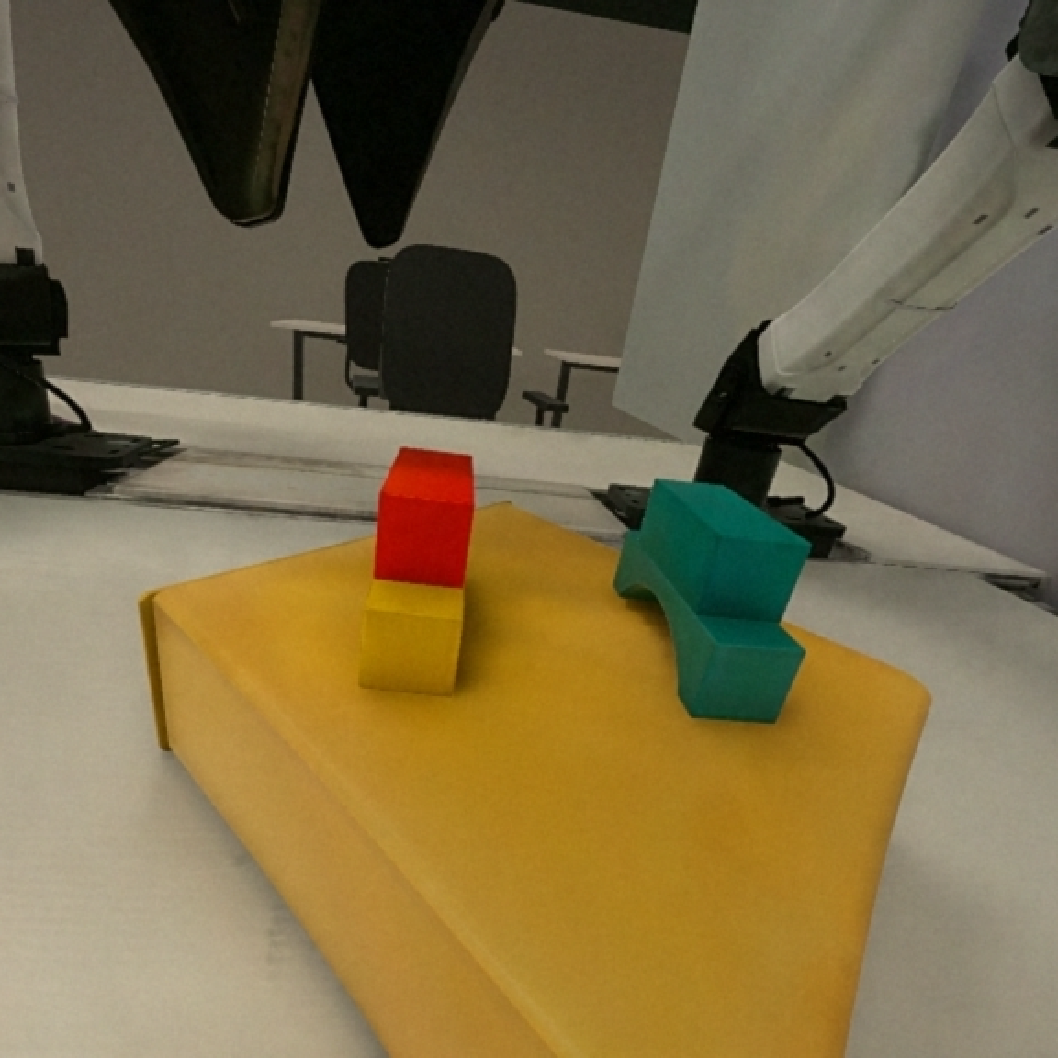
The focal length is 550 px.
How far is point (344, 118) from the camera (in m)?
0.185
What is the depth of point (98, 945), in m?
0.140
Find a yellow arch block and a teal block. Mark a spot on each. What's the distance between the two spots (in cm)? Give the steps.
Yellow arch block: at (406, 612), depth: about 13.5 cm
Teal block: at (759, 583), depth: about 14.8 cm
Difference in the image plane: about 9.5 cm
Depth difference = 14.8 - 13.5 = 1.3 cm
Total distance = sqrt(difference in the image plane^2 + depth difference^2) = sqrt(9.5^2 + 1.3^2) = 9.6 cm
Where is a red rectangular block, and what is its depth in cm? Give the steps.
Location: (438, 546)
Opposite edges: (378, 511), (471, 522)
Size in pixels = sqrt((471 - 378)^2 + (522 - 511)^2) = 94 px
True size: about 2.4 cm
Depth = focal length * true size / size in pixels = 550 * 2.4 / 94 = 14.0 cm
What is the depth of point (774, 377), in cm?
38.8
